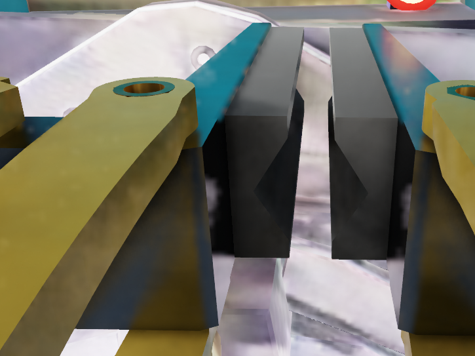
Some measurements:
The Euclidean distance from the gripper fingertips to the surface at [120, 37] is 0.055 m.
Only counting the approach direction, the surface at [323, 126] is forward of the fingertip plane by 0.019 m.
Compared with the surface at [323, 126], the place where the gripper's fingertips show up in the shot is higher.
